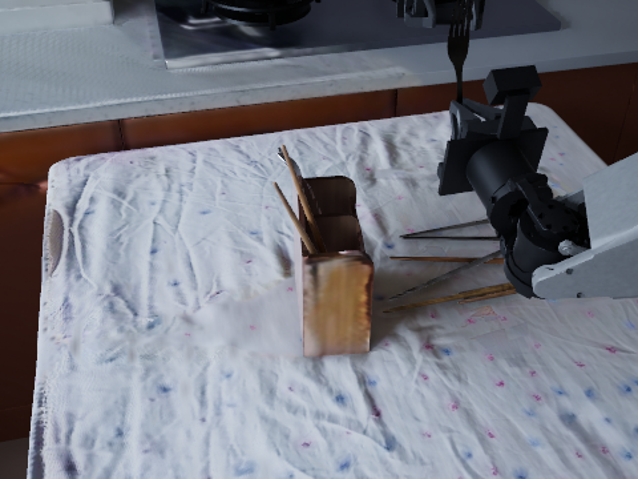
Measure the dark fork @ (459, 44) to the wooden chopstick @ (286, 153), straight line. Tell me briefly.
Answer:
Just about 21.8 centimetres.
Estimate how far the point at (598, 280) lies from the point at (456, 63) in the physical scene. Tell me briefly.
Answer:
Around 28.7 centimetres, point to point.
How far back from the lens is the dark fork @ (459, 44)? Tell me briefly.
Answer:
78.4 centimetres or so.
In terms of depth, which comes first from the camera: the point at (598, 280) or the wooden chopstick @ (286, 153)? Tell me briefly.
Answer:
The point at (598, 280) is closest.
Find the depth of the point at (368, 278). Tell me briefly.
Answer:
77.8 centimetres, roughly.
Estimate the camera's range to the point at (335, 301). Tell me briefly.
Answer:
Depth: 79.3 centimetres.
